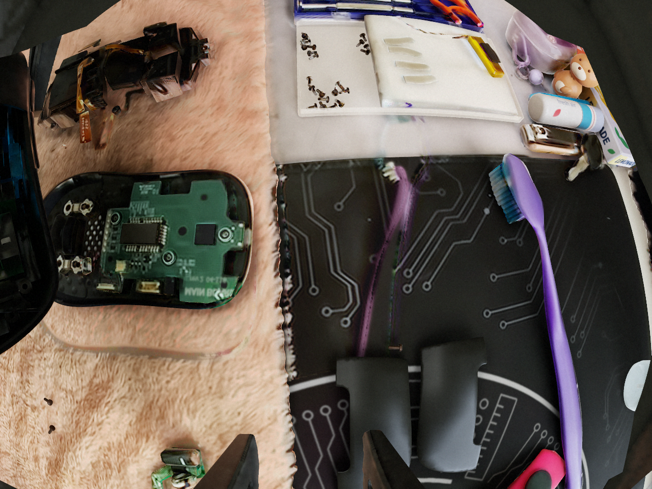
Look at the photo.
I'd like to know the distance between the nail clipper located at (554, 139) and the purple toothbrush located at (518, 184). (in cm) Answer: Roughly 5.9 cm in a straight line.
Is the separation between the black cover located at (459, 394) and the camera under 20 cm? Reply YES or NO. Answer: YES
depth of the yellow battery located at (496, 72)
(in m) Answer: 0.145 m, roughly.
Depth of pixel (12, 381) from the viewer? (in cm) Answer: Pixel (12, 381) sits about 9.6 cm away.
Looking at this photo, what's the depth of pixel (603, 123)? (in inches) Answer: 5.7 in from the camera.
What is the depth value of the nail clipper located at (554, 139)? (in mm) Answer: Estimated at 144 mm.
